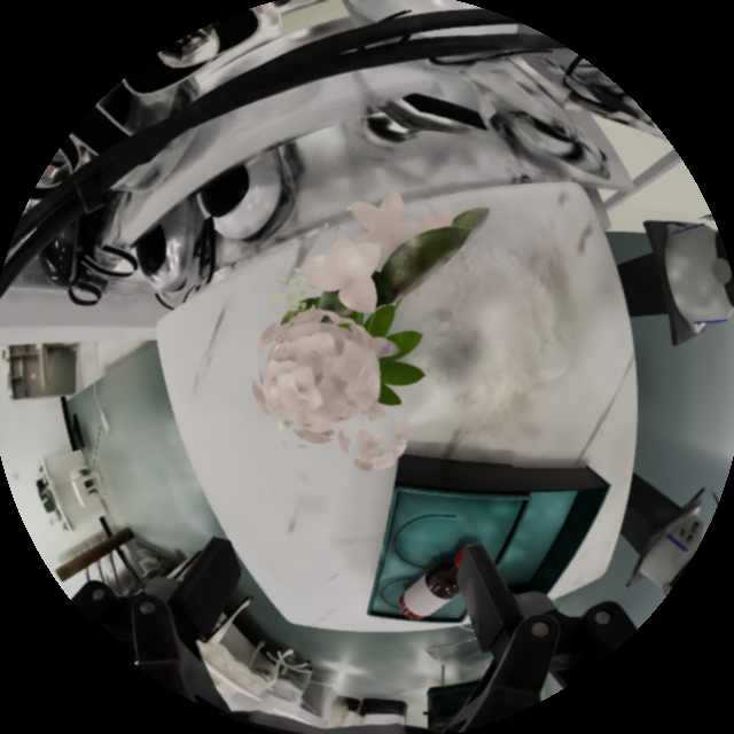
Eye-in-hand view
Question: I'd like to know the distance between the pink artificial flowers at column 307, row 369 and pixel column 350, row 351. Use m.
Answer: 0.020 m or so.

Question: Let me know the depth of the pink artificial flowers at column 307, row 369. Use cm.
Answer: About 10.8 cm.

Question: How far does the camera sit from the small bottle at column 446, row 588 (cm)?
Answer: The small bottle at column 446, row 588 sits about 18.2 cm away.

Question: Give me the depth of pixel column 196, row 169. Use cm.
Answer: That's 36.0 cm.

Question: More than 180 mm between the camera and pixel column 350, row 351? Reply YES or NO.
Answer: NO.

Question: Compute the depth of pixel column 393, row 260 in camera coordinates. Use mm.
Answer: Depth: 144 mm.

